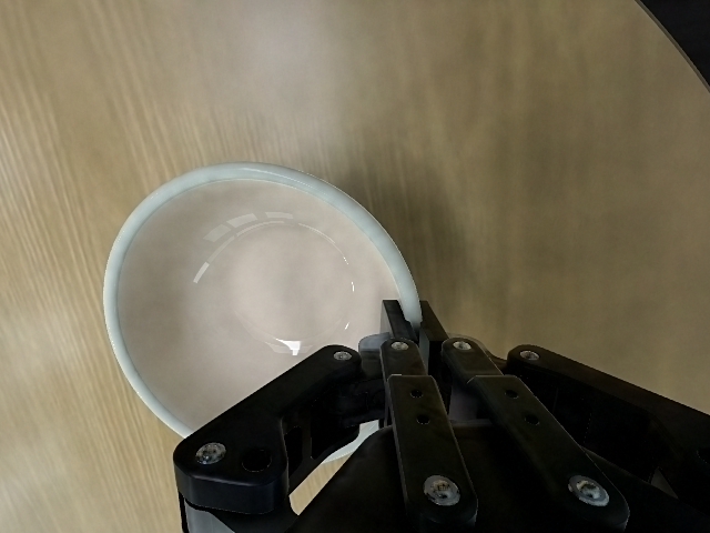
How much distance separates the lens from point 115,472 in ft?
1.090

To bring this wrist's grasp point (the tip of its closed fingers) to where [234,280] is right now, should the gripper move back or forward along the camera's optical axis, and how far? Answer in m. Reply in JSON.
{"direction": "forward", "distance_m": 0.037}

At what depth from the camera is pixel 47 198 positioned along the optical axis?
0.862 ft

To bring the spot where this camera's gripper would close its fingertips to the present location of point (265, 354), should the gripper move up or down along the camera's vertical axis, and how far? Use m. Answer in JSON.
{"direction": "down", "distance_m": 0.024}

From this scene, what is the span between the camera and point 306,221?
0.633 feet

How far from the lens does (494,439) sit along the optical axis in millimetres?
92

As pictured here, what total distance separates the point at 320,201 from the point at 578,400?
0.376 ft

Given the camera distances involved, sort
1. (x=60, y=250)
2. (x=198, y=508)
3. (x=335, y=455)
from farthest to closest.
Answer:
1. (x=60, y=250)
2. (x=335, y=455)
3. (x=198, y=508)

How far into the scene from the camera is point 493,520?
0.072 m

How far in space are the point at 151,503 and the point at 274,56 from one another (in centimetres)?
36.6

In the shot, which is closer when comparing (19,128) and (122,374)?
(19,128)

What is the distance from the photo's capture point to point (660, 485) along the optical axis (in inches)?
3.66

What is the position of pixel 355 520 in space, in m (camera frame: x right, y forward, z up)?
(0.000, 0.071, -0.044)

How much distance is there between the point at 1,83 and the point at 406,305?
29.2 centimetres

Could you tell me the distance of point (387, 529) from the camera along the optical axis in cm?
6.9

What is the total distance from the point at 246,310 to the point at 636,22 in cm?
23.5

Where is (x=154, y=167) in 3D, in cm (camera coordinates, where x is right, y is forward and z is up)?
(-12.7, 24.7, 6.3)

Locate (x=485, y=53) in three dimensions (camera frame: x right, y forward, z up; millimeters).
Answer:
(65, 208, 107)

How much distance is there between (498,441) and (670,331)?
0.679 feet

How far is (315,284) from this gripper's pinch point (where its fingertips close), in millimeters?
55

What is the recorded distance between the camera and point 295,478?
10.3 cm

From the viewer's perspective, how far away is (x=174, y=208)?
0.520 ft

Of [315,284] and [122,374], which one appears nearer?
[315,284]

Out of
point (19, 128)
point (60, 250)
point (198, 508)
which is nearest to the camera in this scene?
point (198, 508)

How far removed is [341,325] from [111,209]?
0.580 feet

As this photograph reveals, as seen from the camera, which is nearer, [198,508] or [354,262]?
[198,508]

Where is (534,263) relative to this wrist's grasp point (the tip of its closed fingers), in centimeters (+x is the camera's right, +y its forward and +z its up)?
(8.1, 6.4, 2.5)
